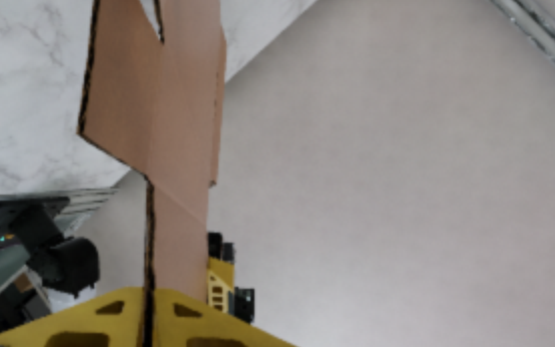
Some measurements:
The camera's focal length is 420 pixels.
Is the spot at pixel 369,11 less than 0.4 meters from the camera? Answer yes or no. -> No.
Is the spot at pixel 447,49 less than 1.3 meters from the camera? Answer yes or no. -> Yes.
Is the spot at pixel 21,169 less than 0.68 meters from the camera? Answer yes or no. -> Yes.
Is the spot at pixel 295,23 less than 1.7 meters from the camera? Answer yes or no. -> Yes.
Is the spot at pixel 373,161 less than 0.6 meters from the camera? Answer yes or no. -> No.
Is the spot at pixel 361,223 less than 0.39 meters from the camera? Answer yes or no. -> No.
